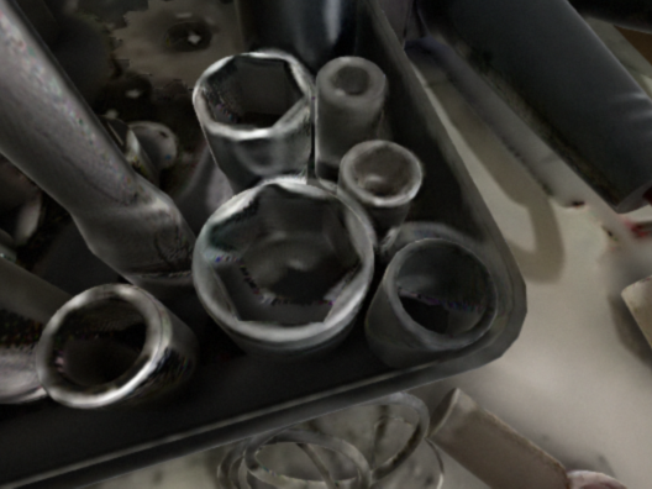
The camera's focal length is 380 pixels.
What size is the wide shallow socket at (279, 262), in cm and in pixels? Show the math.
Actual size ≈ 3.6 cm
Endpoints: (222, 205), (349, 332)
Apparent size = √((349 − 222)² + (332 − 205)²) = 180 px
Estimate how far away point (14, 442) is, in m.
0.08
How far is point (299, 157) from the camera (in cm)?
8.9
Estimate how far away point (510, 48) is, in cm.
9.5
